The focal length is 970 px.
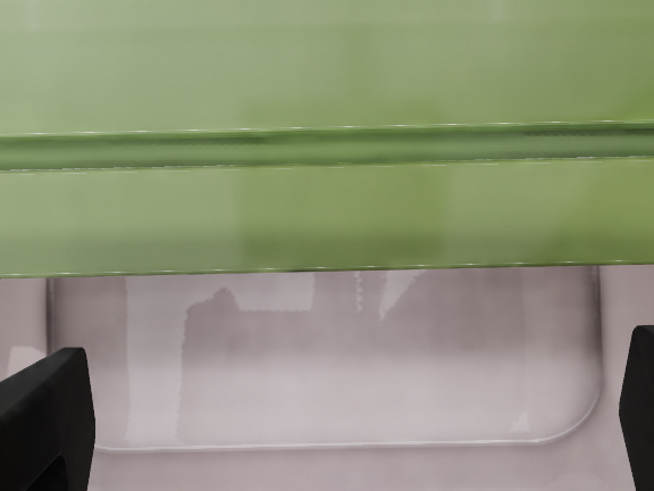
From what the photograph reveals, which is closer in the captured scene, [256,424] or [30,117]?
[30,117]

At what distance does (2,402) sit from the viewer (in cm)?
9.7

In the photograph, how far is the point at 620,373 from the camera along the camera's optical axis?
0.675 ft

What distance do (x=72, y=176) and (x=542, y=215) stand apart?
0.050m

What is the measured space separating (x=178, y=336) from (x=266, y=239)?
4.71 inches

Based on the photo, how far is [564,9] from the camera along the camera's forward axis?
10.3 centimetres

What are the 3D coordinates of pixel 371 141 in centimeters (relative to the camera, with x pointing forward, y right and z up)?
(10.5, 0.5, 1.1)

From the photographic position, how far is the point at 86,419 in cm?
12.4

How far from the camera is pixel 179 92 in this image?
0.335 ft

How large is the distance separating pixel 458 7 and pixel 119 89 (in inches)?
1.45

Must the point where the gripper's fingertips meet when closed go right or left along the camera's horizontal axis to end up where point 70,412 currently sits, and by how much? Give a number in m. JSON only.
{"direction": "left", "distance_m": 0.034}

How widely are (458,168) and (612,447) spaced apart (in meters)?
0.124

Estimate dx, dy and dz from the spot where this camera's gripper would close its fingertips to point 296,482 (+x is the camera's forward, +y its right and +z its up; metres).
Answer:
(0.081, -0.010, -0.033)

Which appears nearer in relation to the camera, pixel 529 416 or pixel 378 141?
pixel 378 141

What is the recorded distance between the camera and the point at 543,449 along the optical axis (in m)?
0.215

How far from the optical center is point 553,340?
21.7 centimetres

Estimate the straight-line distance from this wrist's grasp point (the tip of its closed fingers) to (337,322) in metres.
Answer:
0.091

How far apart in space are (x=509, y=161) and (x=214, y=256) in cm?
3.3

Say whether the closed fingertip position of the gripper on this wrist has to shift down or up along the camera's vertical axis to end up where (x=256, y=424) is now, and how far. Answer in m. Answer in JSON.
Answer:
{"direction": "down", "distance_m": 0.023}

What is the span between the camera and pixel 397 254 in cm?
10.2

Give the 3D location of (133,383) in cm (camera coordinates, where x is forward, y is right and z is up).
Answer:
(21.7, -4.3, -3.1)

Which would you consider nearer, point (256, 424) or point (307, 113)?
point (307, 113)

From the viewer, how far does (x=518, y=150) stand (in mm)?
105

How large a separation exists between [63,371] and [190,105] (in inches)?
1.37

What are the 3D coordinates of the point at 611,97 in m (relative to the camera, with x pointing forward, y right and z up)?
(0.103, 0.030, 0.016)
